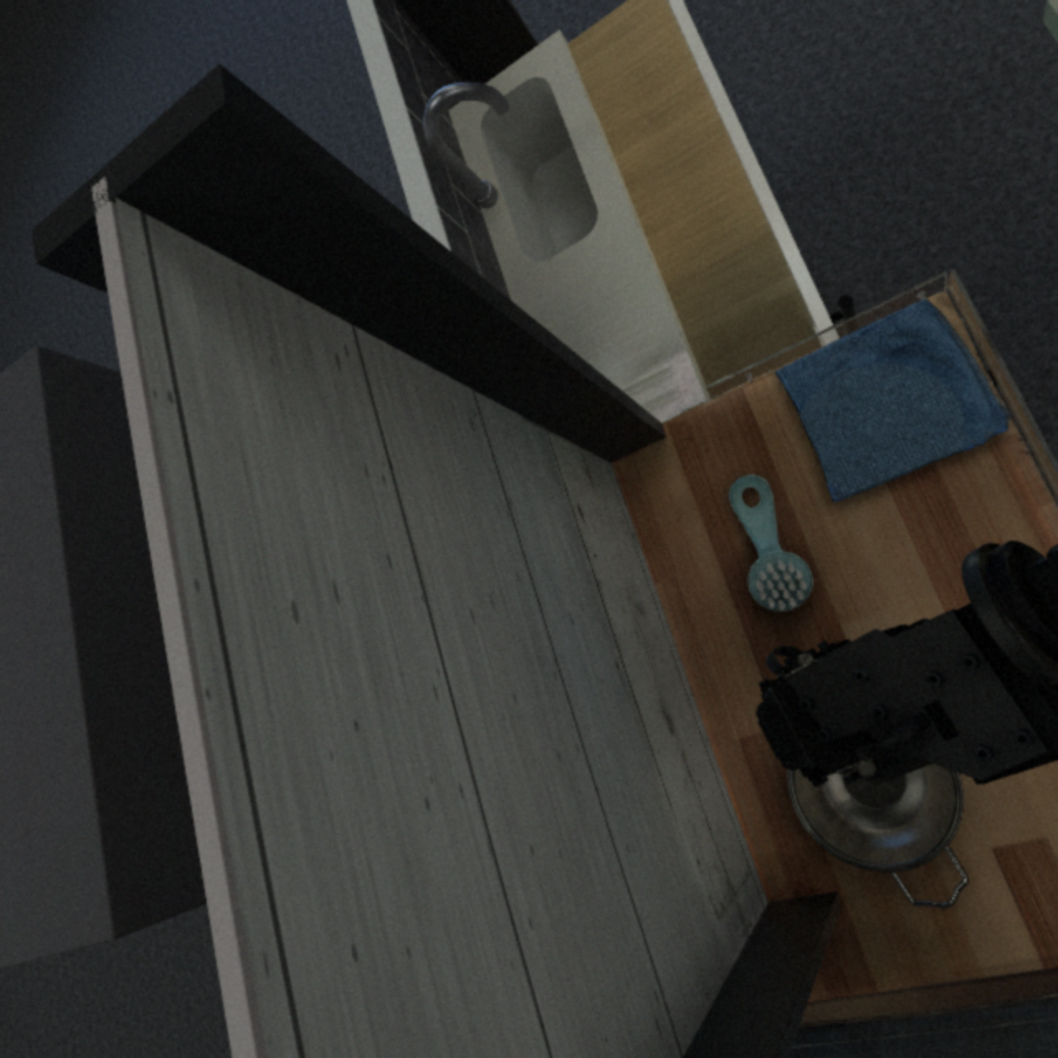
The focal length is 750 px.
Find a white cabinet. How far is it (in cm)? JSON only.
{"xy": [789, 248], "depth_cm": 65.6}
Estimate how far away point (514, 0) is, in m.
1.43
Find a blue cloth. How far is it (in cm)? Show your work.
Position in the image: (873, 376)
Edge pixels: (862, 327), (924, 465)
Apparent size = √((924 - 862)² + (465 - 327)²) = 151 px
Real size ≈ 10.3 cm
Depth = focal length · real size / apparent size = 750 · 10.3 / 151 = 51.2 cm
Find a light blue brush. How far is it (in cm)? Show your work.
Position in the image: (782, 579)
Edge pixels: (733, 484), (793, 608)
Apparent size = √((793 - 733)² + (608 - 484)²) = 138 px
Real size ≈ 9.7 cm
Depth = focal length · real size / apparent size = 750 · 9.7 / 138 = 52.7 cm
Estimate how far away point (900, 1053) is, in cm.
43.0
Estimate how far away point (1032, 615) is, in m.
0.20
